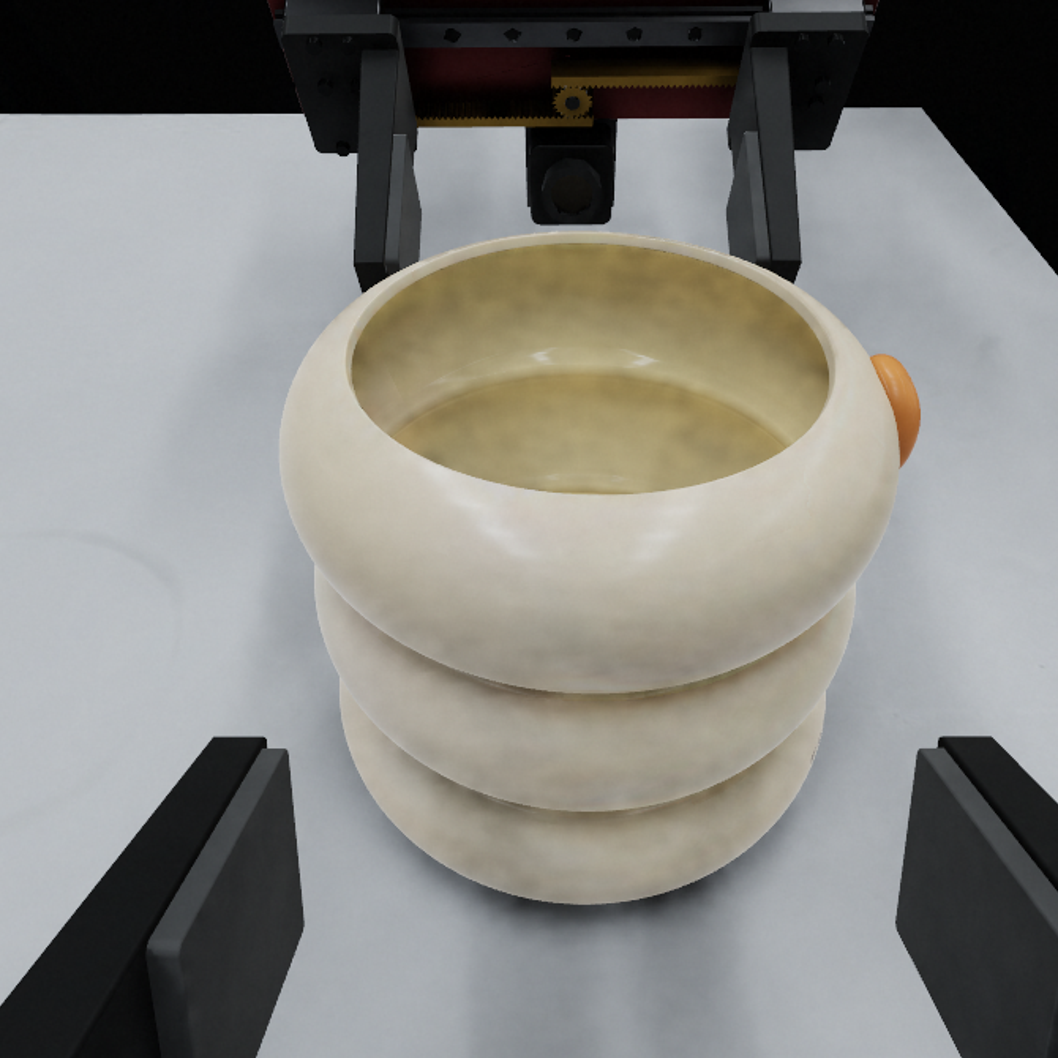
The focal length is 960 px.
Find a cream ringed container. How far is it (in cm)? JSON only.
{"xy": [455, 452], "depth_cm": 21.9}
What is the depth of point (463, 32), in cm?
23.6
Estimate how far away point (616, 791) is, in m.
0.151
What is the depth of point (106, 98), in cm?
121.7
